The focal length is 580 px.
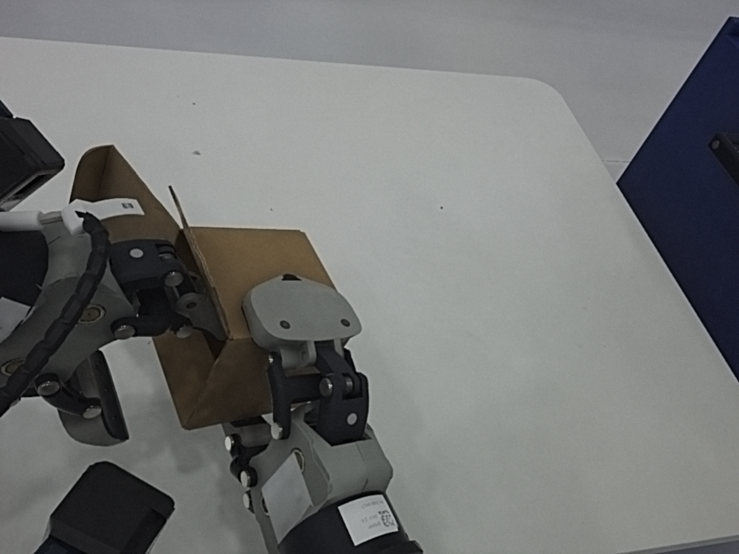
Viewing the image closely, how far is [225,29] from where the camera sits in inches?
79.62

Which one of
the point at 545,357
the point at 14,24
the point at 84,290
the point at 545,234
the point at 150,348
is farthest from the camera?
the point at 14,24

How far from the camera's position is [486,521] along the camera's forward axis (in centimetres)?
39.7

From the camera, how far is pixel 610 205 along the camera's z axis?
648 mm

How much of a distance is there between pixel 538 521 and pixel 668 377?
7.74 inches

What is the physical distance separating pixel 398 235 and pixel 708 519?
340 mm

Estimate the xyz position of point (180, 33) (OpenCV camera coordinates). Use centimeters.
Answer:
(-64.2, -82.9, 195.9)

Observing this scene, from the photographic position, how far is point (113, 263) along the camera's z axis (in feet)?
0.803

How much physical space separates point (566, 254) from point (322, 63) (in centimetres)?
38.2

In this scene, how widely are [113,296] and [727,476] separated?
471 millimetres

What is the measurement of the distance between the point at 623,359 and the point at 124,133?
0.521 meters

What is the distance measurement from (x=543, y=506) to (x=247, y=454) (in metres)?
0.226

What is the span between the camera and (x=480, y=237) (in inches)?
22.64

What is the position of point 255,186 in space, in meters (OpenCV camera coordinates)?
(-0.112, -0.088, 0.561)

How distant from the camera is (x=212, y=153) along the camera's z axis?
579mm

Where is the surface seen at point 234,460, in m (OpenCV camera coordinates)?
(-0.072, 0.097, 0.305)

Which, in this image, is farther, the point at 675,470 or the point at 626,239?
the point at 626,239

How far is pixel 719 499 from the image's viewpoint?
44.1 cm

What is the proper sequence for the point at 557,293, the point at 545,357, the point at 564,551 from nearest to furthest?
1. the point at 564,551
2. the point at 545,357
3. the point at 557,293

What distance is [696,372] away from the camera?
1.696 feet

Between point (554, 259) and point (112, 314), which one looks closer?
point (112, 314)

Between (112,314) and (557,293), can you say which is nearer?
(112,314)

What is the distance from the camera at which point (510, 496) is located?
41.2 cm
